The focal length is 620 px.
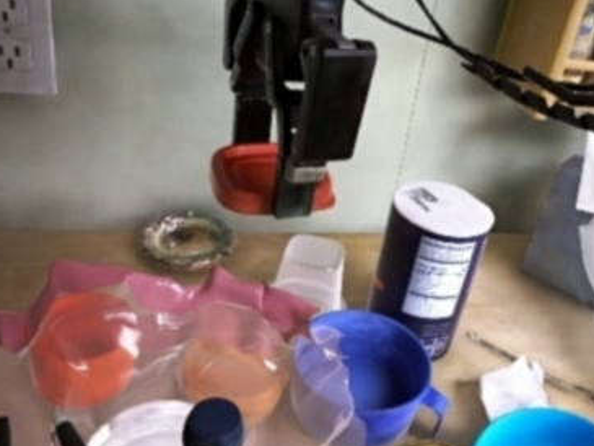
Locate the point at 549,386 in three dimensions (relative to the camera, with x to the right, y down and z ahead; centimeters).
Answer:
(22.4, 14.6, 53.5)

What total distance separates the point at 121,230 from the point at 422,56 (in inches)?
14.27

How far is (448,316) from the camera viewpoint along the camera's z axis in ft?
1.692

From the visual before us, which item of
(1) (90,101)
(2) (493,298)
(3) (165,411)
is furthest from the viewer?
(2) (493,298)

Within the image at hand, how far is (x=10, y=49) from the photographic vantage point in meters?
0.551

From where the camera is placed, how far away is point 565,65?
545mm

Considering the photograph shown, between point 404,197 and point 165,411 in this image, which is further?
point 404,197

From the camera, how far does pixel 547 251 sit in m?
0.648

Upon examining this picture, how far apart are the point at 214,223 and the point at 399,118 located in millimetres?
226

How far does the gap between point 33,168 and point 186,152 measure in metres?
0.141

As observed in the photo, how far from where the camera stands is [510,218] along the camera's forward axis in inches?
30.13

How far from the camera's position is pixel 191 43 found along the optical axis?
57.8cm

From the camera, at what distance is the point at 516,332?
23.30 inches

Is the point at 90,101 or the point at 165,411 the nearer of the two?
the point at 165,411

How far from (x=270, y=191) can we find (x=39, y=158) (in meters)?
0.354

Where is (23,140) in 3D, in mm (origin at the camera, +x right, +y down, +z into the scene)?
(-250, -77, 604)

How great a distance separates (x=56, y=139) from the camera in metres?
0.608
